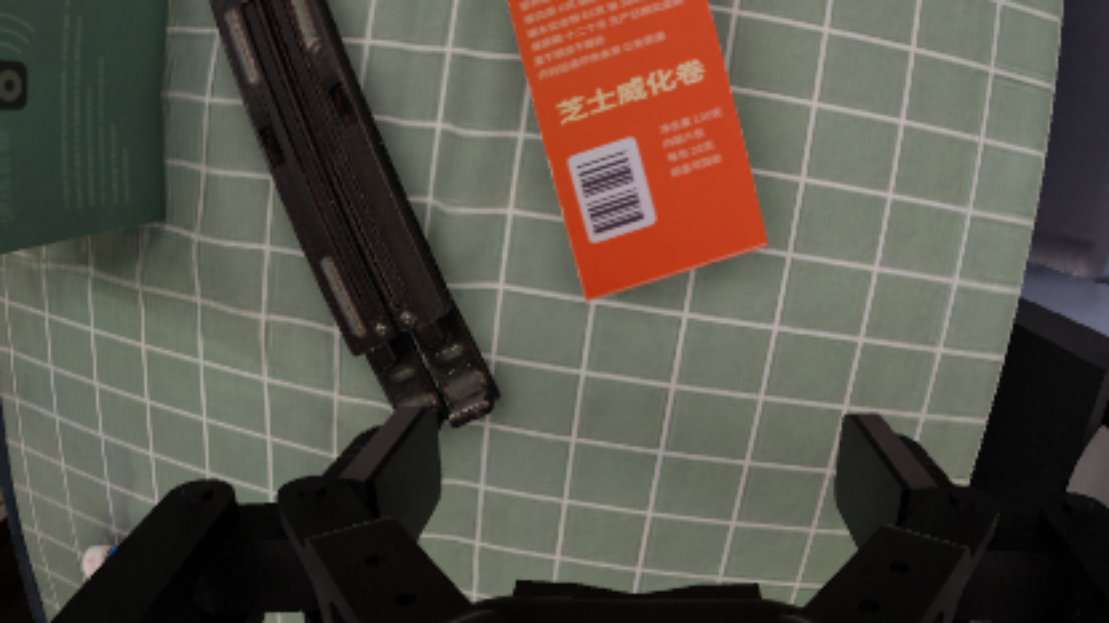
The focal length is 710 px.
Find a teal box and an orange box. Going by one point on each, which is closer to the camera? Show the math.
Teal box: at (44, 49), depth ~ 23.4 cm
Orange box: at (615, 22), depth ~ 28.7 cm
Depths: 23.4 < 28.7
Closer to the camera: teal box
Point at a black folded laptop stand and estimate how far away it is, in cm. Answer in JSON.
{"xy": [338, 164], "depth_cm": 32.8}
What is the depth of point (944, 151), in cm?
34.5
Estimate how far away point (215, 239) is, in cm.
34.4
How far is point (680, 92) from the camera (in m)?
0.29
